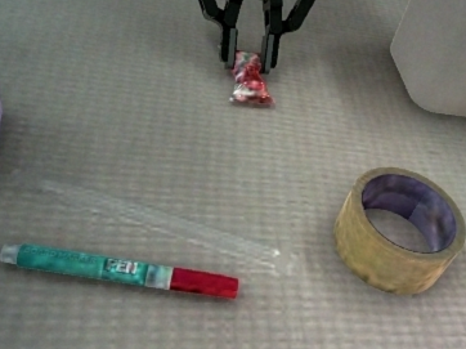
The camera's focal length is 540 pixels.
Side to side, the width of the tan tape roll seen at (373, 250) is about 0.087 meters.
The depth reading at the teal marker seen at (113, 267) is 0.341 meters.
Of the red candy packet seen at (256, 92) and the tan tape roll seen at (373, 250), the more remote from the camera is the red candy packet.
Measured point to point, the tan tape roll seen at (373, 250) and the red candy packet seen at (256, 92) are 0.207 meters apart.
